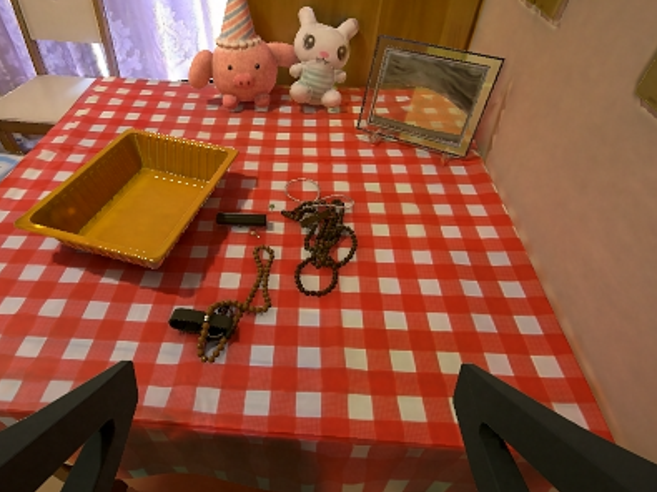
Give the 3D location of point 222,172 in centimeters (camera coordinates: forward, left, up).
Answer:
(57.6, 16.4, 11.2)

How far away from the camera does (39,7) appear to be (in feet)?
4.536

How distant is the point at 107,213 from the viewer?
0.566 m

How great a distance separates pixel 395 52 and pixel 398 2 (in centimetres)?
18.2

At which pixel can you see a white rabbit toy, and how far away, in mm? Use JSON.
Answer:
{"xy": [316, 77], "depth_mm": 794}

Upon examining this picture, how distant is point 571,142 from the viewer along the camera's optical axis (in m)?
0.517

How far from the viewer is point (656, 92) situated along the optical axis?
0.388 metres

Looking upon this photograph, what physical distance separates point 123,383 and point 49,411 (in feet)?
0.081

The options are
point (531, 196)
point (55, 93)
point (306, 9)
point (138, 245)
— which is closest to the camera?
point (138, 245)

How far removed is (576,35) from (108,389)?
24.78 inches

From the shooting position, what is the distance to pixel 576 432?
76 mm

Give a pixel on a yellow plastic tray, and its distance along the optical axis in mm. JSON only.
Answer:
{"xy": [147, 168], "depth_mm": 652}

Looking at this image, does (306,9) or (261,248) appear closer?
(261,248)

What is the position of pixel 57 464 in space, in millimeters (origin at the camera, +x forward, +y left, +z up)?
(70, 52, -41)

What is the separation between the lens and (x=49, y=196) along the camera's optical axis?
0.497m

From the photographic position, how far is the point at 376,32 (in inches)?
32.90

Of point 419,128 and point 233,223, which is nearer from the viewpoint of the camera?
point 233,223

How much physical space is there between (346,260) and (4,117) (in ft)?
4.834

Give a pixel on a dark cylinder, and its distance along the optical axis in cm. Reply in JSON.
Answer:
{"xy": [255, 218], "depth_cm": 56.8}

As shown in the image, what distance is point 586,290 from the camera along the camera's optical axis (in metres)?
0.478

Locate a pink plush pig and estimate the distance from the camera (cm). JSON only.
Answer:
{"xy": [250, 73], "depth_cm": 76.4}

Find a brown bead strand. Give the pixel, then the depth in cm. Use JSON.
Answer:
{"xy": [260, 273], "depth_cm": 51.5}
